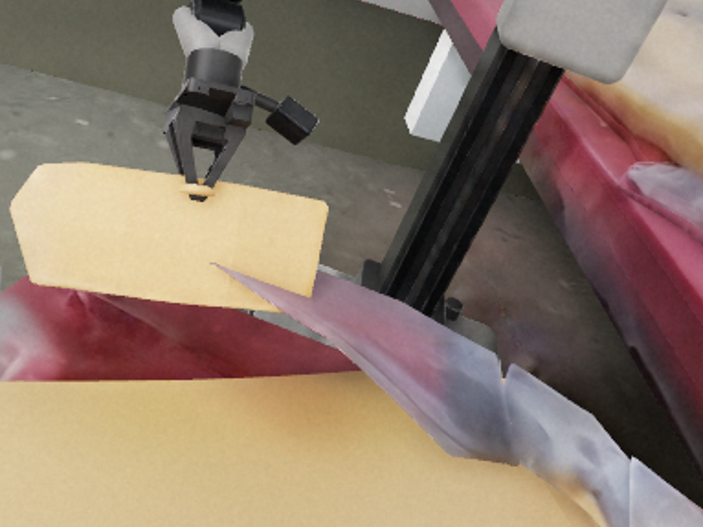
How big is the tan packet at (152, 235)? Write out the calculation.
Actual span ≈ 29.1 cm
Endpoints: (13, 216), (319, 258)
Span in pixels = √((319 - 13)² + (258 - 216)²) = 309 px
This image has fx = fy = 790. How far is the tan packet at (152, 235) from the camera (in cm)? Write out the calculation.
Depth = focal length · actual span / span in pixels = 790 · 29.1 / 309 = 74.4 cm
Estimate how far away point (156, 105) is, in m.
2.261
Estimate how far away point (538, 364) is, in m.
1.812
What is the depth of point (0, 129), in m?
1.917
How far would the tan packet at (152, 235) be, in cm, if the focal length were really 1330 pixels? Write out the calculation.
Depth = focal length · actual span / span in pixels = 1330 · 29.1 / 309 = 125.3 cm
